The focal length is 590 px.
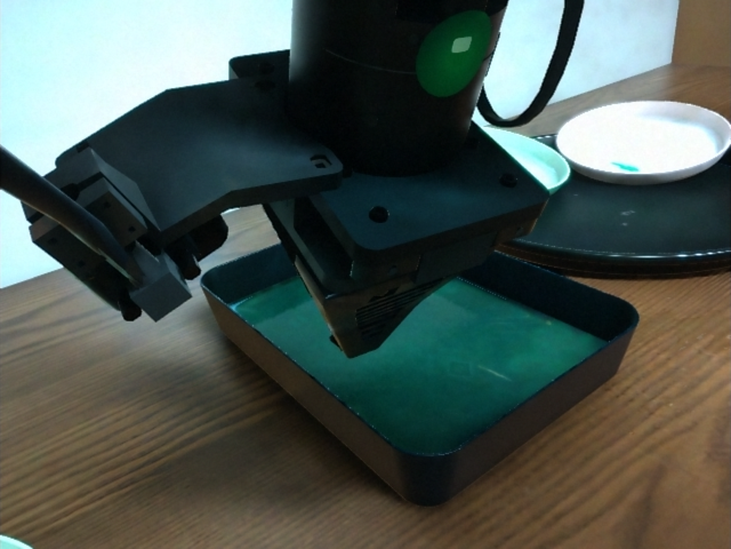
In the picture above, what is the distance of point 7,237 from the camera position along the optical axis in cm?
56.1

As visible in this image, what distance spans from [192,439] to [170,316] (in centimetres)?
16.1

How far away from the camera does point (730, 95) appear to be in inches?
37.27

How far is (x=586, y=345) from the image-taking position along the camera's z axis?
1.239 ft

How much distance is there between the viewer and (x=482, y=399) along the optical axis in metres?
0.342

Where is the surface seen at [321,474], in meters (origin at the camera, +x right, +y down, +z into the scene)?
(-0.024, 0.109, 0.321)

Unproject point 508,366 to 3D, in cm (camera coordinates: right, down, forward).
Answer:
(9.0, 5.7, 36.7)

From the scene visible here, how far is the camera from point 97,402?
39.7 centimetres

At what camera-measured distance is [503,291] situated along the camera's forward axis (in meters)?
0.439

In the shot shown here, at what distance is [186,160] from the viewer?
156 mm

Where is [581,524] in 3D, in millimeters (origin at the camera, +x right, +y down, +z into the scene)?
(102, 118, 277)

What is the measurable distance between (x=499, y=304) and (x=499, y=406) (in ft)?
0.368

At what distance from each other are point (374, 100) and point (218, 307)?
11.85 inches

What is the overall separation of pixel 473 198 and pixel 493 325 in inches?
10.10

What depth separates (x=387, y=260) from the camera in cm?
15.1

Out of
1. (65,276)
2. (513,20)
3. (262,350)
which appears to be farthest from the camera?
(513,20)

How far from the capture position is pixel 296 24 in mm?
152

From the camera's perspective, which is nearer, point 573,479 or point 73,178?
point 73,178

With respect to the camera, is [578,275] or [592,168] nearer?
[578,275]

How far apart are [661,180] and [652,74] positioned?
644 mm

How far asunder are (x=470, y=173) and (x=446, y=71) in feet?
0.121

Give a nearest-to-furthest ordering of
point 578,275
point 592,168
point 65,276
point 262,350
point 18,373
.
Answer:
point 262,350 < point 18,373 < point 578,275 < point 65,276 < point 592,168

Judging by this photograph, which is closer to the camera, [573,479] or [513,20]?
[573,479]
